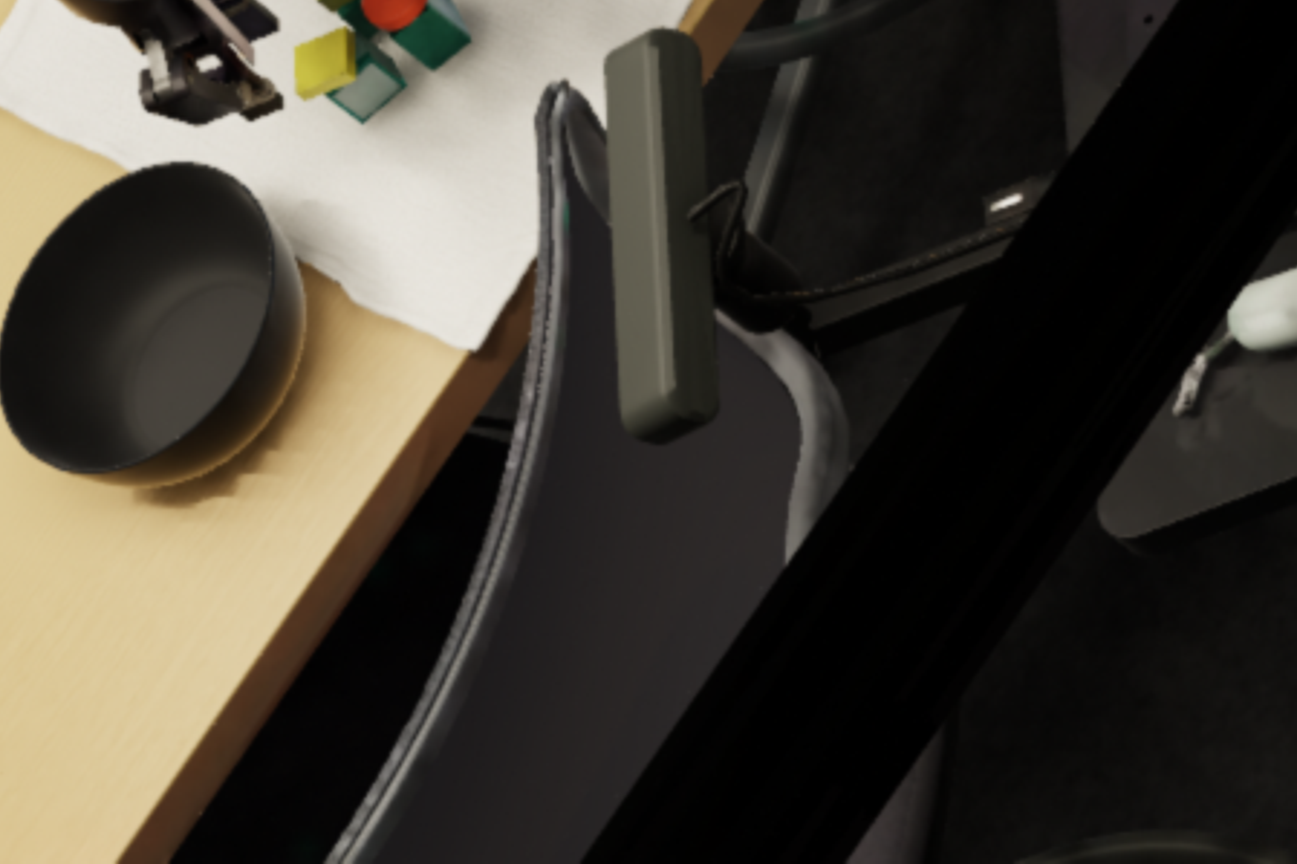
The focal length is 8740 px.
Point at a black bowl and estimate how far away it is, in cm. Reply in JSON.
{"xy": [108, 327], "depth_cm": 444.2}
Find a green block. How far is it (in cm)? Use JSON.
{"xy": [440, 36], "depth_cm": 438.3}
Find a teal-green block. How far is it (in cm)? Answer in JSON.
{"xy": [368, 59], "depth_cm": 438.3}
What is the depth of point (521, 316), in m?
4.320
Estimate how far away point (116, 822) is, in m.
4.308
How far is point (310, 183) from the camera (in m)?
4.419
